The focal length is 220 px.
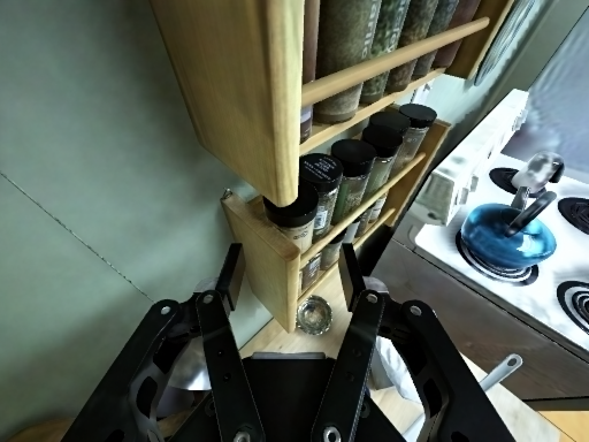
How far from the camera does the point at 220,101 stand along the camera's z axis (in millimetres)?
115

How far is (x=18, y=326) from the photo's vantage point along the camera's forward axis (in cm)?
15.3

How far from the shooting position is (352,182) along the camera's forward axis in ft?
0.808

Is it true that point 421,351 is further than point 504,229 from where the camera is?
No

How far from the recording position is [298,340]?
1.703 ft

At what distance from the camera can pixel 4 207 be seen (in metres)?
0.116

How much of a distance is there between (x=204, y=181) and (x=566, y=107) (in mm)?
1374

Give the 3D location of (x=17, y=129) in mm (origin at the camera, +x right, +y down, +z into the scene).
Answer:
(-131, -43, 105)

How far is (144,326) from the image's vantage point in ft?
0.317

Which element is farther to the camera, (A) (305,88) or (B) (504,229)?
(B) (504,229)

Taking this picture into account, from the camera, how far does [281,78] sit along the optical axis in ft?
0.265

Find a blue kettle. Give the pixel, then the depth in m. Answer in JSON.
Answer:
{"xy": [502, 236], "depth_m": 0.586}

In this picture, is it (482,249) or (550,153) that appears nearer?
(482,249)

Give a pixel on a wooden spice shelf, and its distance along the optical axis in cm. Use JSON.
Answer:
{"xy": [284, 257], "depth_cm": 17.7}

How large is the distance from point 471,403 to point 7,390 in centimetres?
30.7

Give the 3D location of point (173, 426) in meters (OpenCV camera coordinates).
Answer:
(-0.162, 0.275, 0.297)

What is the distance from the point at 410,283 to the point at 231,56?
0.892 m

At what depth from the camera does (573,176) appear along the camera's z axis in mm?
942

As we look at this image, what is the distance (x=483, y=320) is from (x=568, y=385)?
21.7 cm
